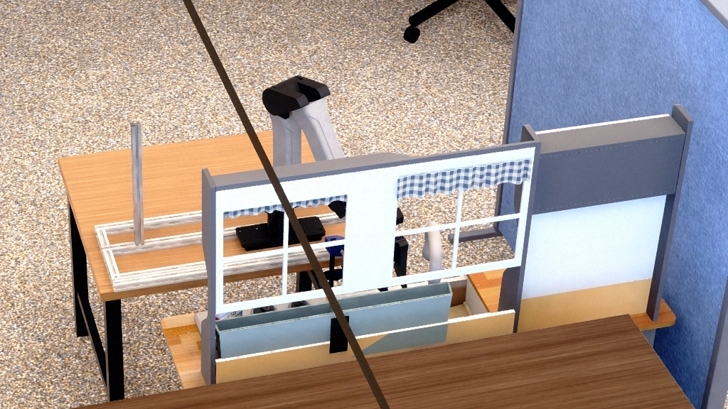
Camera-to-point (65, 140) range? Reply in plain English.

Approximately 5.40 m.

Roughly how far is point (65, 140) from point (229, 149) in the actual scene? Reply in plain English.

My estimate is 1.11 m.

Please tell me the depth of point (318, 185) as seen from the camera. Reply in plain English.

3.45 m or so.

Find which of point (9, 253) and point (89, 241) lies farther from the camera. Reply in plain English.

Point (9, 253) is more distant.

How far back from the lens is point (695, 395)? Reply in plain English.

Roughly 4.01 m.

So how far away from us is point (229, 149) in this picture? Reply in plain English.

Looks like 4.44 m.

